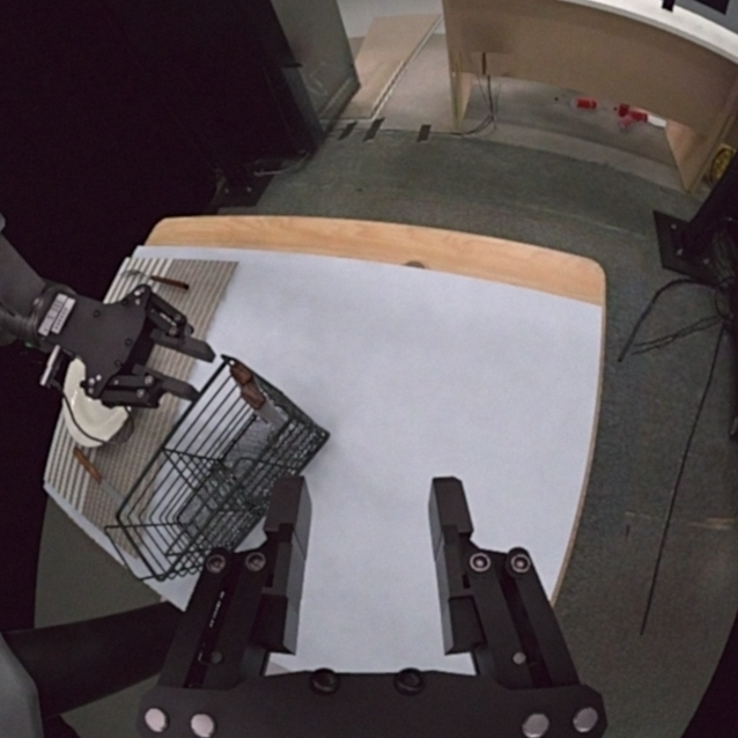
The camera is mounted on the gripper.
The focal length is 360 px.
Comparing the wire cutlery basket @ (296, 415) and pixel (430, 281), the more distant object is pixel (430, 281).
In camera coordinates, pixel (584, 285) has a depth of 40 cm.
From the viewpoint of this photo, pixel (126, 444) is 44 cm away.
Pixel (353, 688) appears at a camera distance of 5 cm.
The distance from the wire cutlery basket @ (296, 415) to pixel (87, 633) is 49 cm.
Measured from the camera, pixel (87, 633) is 31 cm away.
